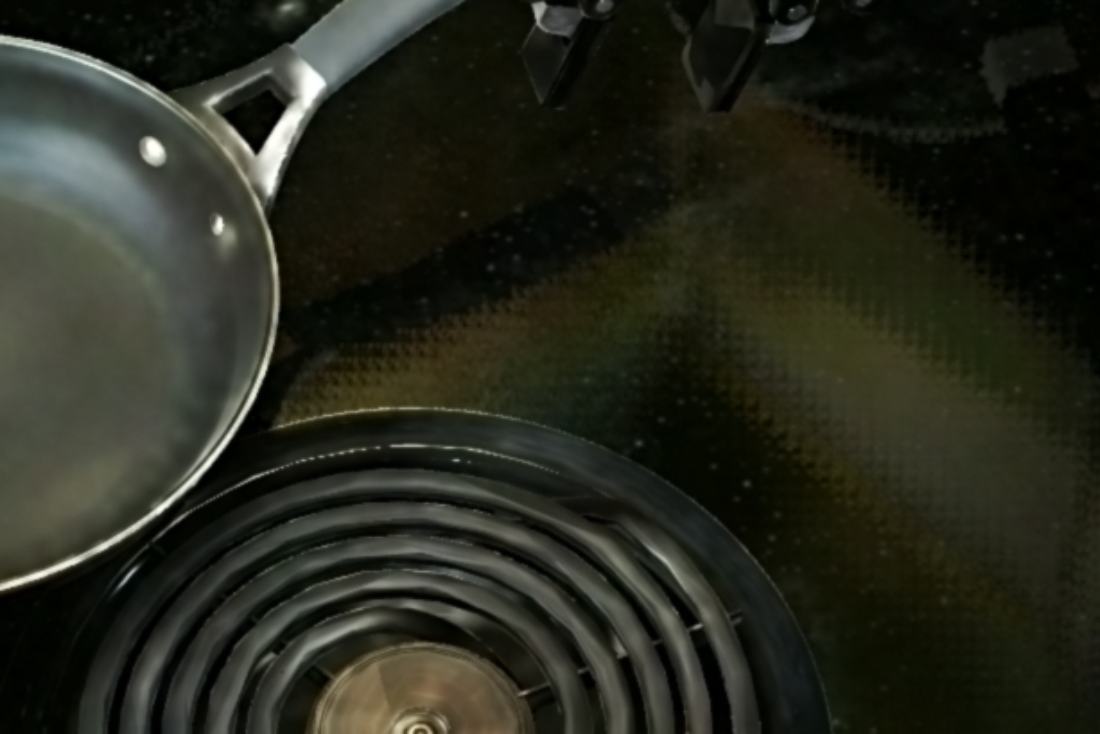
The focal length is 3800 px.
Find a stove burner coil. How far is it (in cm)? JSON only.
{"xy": [381, 681], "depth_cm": 107.3}
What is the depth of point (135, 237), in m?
1.169
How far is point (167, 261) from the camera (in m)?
1.161
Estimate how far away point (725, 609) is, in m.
1.098
